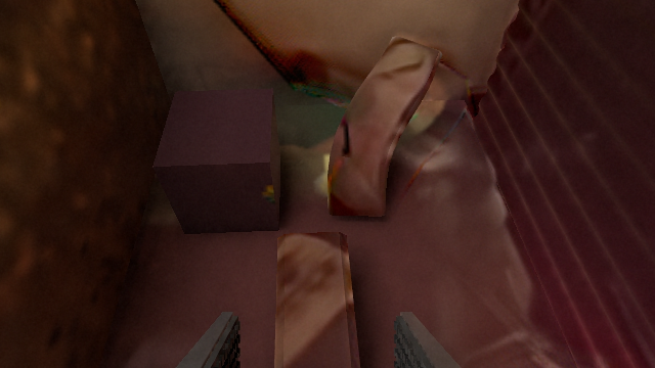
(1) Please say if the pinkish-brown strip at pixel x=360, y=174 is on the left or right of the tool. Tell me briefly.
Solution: I'm going with right.
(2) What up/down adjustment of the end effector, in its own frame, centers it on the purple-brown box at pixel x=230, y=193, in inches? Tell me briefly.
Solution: You'd move 2.0 inches up.
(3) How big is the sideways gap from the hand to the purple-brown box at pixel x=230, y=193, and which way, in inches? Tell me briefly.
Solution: My estimate is 1.9 inches left.
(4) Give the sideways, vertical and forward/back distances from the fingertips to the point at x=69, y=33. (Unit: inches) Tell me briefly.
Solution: Go 4.5 inches left, 5.1 inches up and 1.0 inches forward.
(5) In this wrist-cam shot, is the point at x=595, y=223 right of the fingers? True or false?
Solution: true
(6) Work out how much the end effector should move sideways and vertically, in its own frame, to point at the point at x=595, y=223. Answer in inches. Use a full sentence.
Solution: It's 5.1 inches right and 1.6 inches up in the gripper's frame.
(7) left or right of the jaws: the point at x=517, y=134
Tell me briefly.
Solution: Right, as far as I can tell.
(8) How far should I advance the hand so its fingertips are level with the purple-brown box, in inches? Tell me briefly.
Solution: Close to 2.7 inches.
